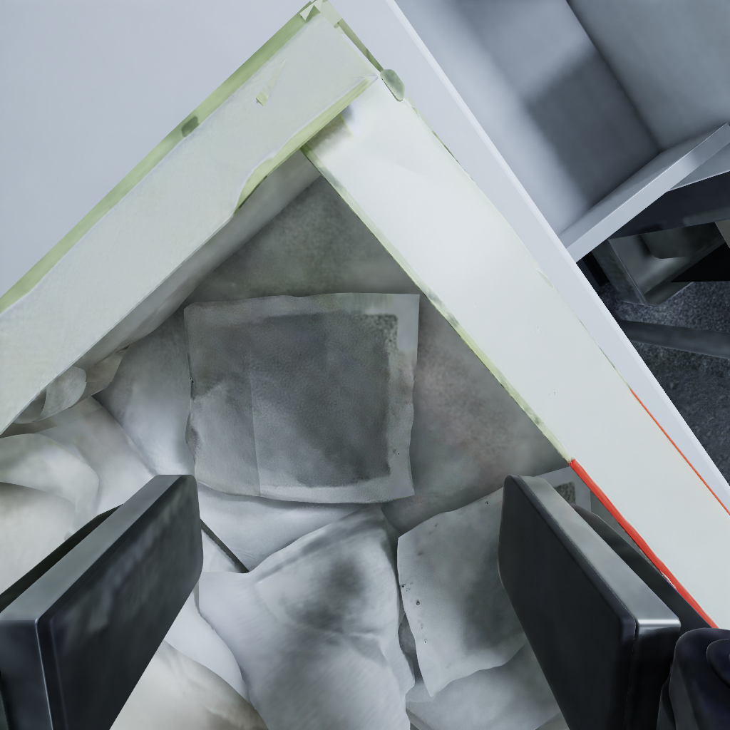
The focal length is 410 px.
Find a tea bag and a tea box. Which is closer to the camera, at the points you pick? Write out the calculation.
Tea bag: at (311, 418), depth ≈ 12.3 cm
Tea box: at (140, 223), depth ≈ 7.0 cm
Depths: 7.0 < 12.3
Answer: tea box
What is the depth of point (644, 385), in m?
0.20
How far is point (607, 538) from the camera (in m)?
0.06
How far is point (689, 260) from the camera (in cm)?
89.1
